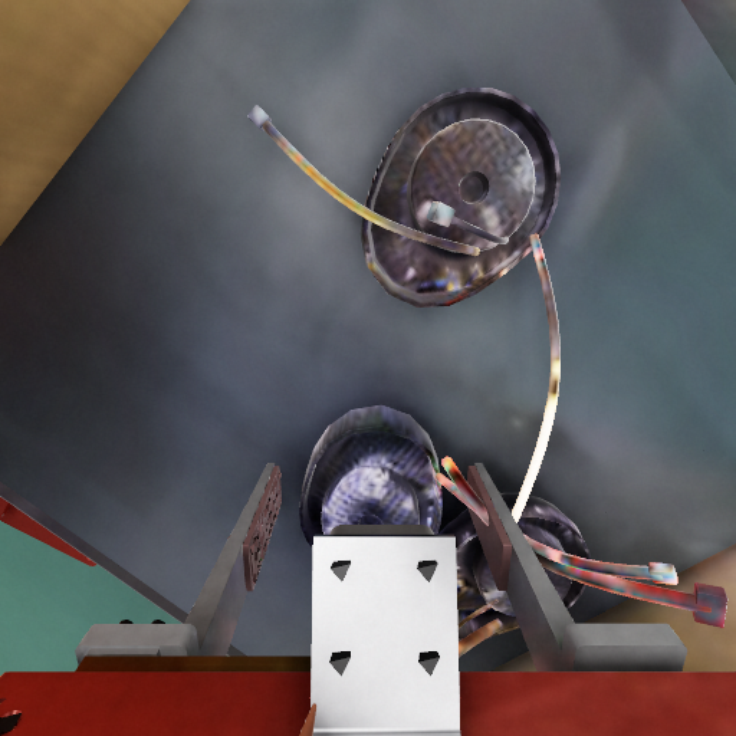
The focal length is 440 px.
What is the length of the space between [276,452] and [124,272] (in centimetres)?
11.3

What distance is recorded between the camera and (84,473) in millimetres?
236

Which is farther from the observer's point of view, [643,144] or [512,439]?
[512,439]

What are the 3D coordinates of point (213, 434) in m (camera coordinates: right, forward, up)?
(-0.080, 0.229, -0.035)

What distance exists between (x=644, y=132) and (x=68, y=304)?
0.884ft

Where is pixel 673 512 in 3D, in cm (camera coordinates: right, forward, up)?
(16.8, 24.3, -8.0)

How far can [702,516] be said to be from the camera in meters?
0.243

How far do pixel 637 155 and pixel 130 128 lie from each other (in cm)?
21.7

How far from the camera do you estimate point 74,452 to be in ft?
0.763

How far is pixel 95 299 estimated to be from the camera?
0.684 feet

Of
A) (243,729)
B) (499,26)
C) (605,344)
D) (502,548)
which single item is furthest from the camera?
(605,344)

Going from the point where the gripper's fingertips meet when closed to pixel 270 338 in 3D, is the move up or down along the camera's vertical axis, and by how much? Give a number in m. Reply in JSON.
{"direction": "up", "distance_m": 0.067}

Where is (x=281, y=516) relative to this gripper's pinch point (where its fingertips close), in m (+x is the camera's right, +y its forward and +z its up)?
(-0.051, 0.042, -0.029)

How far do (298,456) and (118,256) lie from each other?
0.129 meters

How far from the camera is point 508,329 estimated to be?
0.696 feet

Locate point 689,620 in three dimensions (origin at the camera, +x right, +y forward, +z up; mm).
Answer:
(169, 232, -133)

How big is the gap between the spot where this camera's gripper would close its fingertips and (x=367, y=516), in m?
0.016

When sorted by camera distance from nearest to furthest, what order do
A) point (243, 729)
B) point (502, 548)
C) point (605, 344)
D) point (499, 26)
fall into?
point (243, 729) < point (502, 548) < point (499, 26) < point (605, 344)

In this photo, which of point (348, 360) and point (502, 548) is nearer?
point (502, 548)

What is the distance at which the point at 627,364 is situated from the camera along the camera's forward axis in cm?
21.7

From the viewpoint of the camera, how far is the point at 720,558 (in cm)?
24.7

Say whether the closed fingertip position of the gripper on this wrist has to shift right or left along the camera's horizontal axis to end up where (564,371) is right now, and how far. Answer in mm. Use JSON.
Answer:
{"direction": "right", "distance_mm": 94}

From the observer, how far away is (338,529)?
96 millimetres

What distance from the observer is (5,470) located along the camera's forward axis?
23.6cm

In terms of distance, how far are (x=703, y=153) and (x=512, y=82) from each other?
0.088 metres

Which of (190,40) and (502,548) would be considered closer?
(502,548)

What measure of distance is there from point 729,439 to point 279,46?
0.284m
